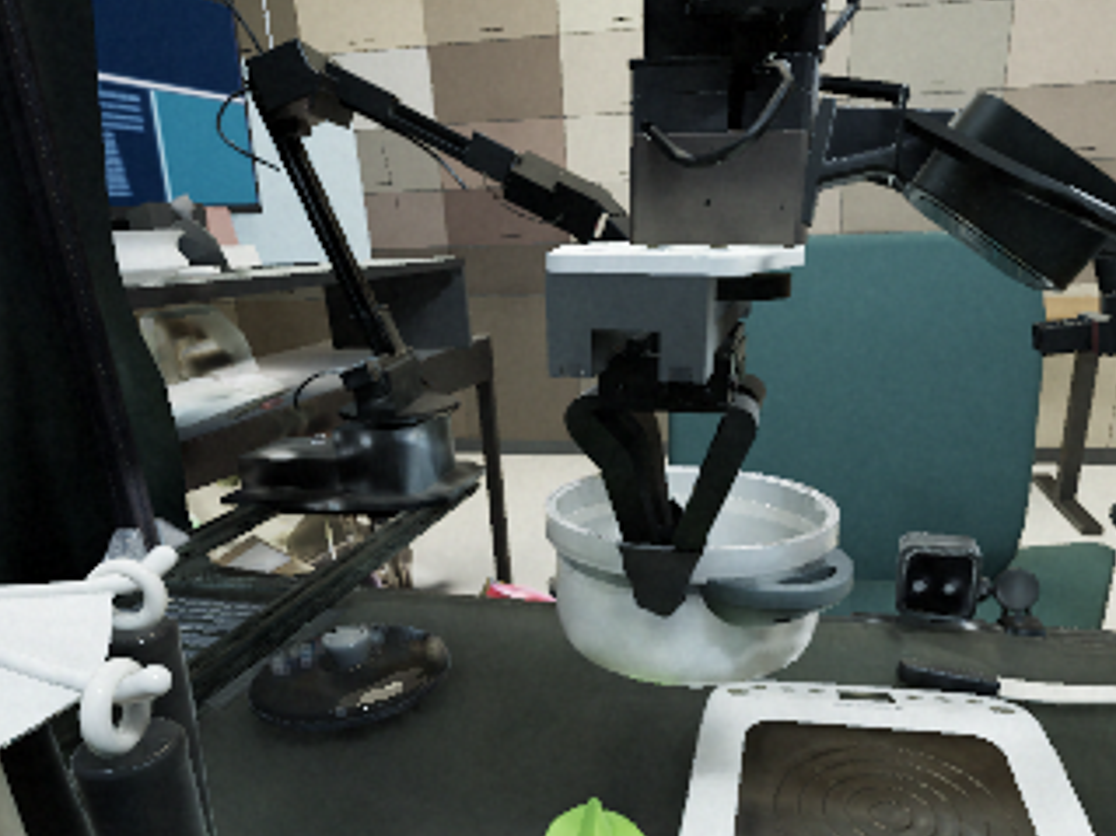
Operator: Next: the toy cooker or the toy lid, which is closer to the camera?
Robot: The toy cooker.
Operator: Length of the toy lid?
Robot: 11.1 centimeters.
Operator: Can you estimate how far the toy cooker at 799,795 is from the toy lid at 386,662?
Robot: 26.1 centimeters.
